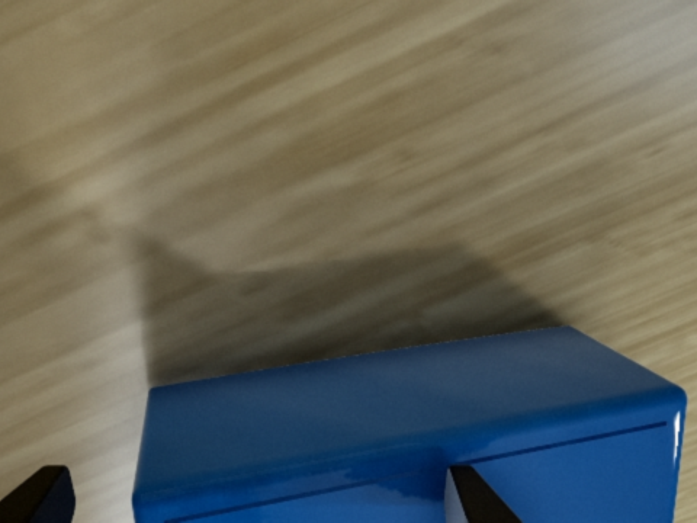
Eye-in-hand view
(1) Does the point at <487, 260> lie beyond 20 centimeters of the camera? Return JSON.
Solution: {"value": false}
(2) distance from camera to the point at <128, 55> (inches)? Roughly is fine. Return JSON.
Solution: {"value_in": 4}
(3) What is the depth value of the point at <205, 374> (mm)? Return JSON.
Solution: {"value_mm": 152}
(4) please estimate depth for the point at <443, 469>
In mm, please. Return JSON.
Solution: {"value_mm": 120}
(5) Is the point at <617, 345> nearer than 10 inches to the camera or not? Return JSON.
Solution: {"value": true}
